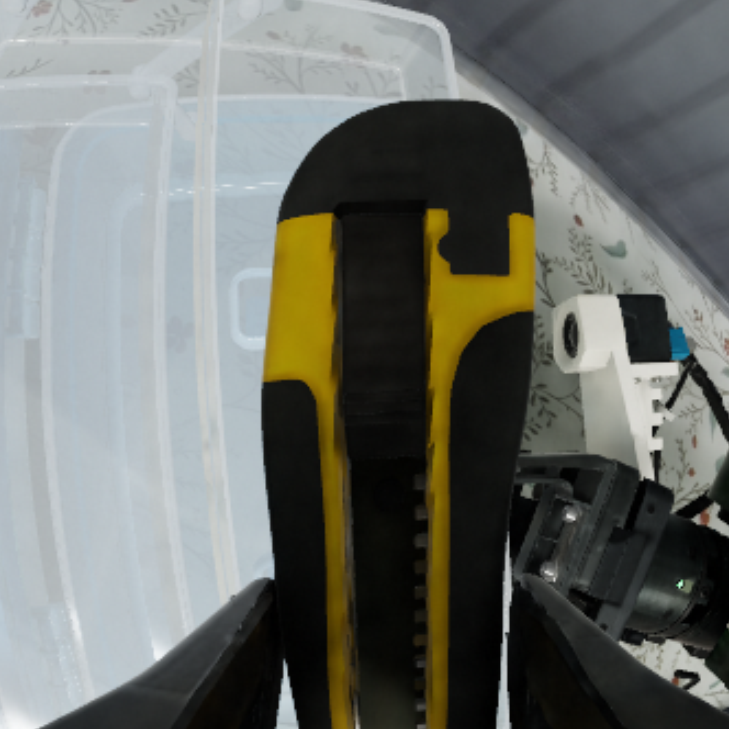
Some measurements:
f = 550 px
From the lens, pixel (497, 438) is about 7.2 centimetres away.
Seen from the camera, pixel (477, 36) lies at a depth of 32.8 centimetres.
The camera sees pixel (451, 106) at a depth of 7.7 centimetres.
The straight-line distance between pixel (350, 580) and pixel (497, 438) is 2.8 centimetres.
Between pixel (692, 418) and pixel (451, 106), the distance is 38.2 centimetres.
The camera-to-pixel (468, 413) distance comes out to 7.1 centimetres.
